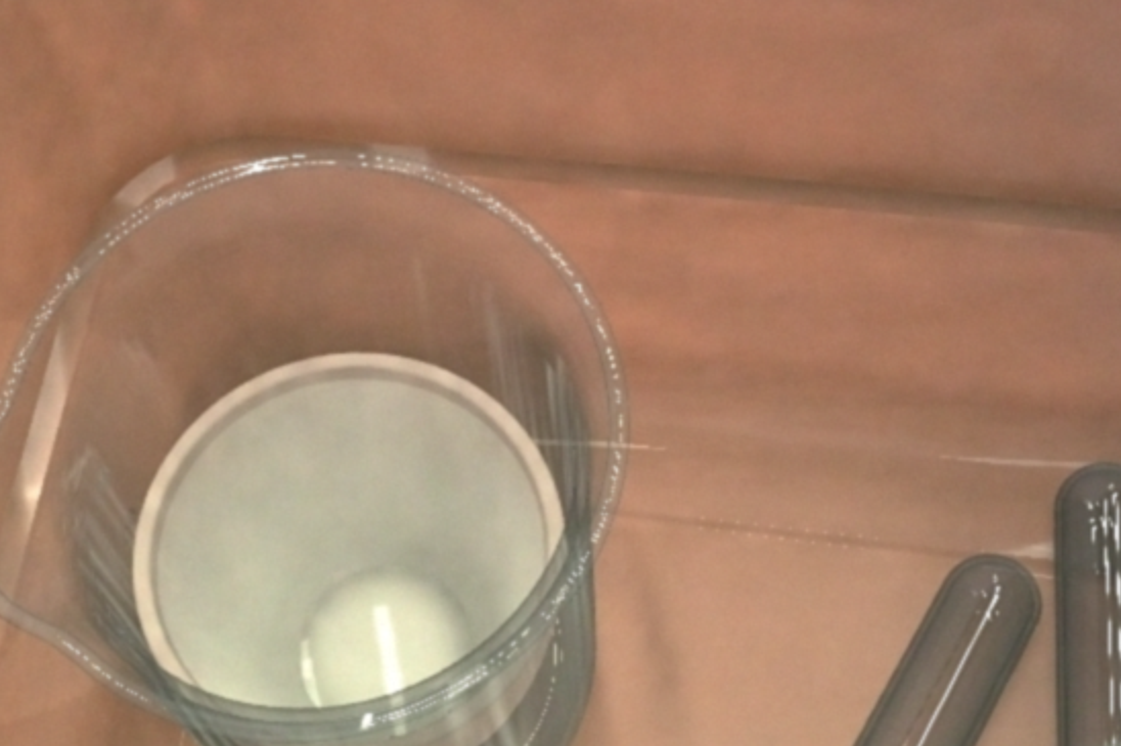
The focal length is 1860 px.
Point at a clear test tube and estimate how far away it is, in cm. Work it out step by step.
Pixel: (954, 630)
Endpoints: (884, 688), (977, 740)
Span in the image = sqrt((977 - 884)^2 + (740 - 688)^2) = 107 px
Real span: about 1.1 cm
Depth = focal length * real span / span in the image = 1860 * 1.1 / 107 = 19.1 cm
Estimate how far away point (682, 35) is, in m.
0.186
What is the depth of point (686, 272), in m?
0.216
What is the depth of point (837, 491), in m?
0.232
